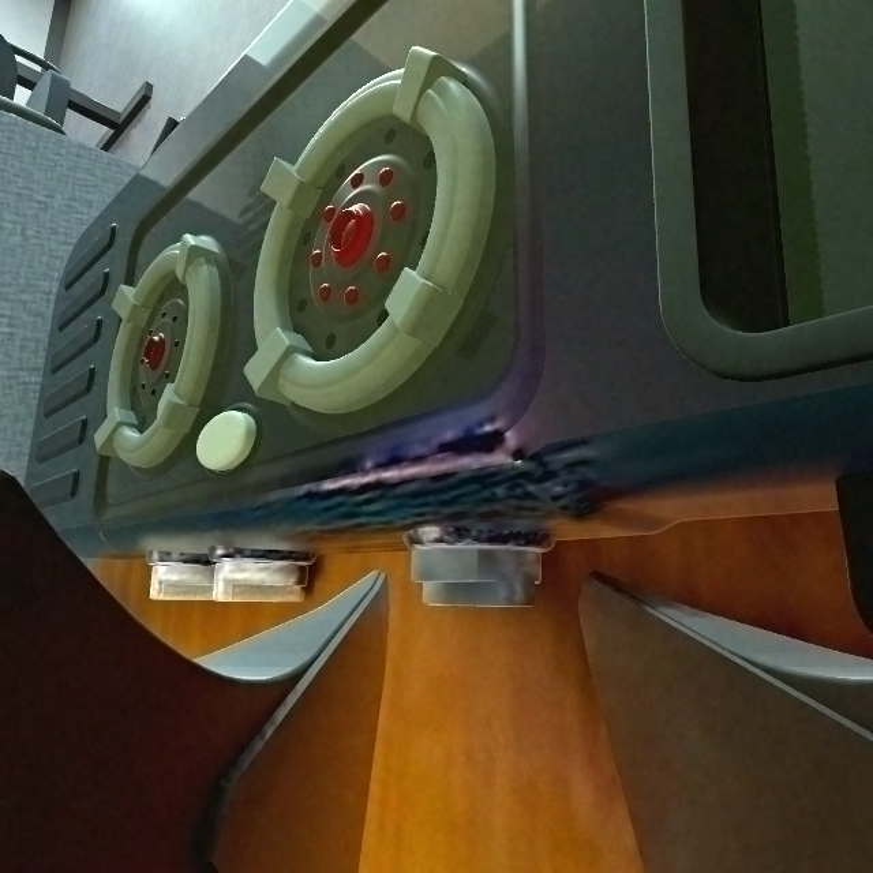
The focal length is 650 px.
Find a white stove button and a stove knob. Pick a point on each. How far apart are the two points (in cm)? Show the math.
White stove button: pixel (223, 450), depth ≈ 18.4 cm
Stove knob: pixel (491, 587), depth ≈ 13.2 cm
Offset in the image plane ≈ 7.6 cm
Depth offset = 18.4 − 13.2 = 5.2 cm
Total distance = √(offset in the image plane² + depth offset²) = √(7.6² + 5.2²) = 9.2 cm
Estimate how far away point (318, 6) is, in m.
0.20
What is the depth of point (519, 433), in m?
0.11
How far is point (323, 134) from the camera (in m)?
0.17
